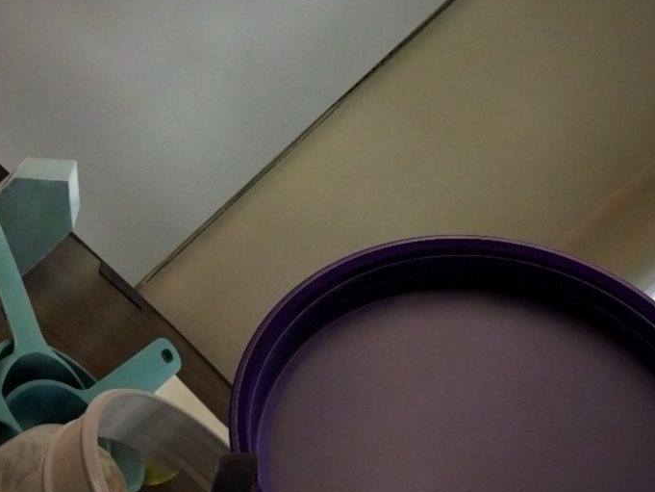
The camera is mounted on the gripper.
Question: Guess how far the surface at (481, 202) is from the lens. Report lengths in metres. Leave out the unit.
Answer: 1.98

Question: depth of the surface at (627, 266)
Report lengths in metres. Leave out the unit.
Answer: 1.75

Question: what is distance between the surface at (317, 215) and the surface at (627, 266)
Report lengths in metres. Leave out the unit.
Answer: 0.65

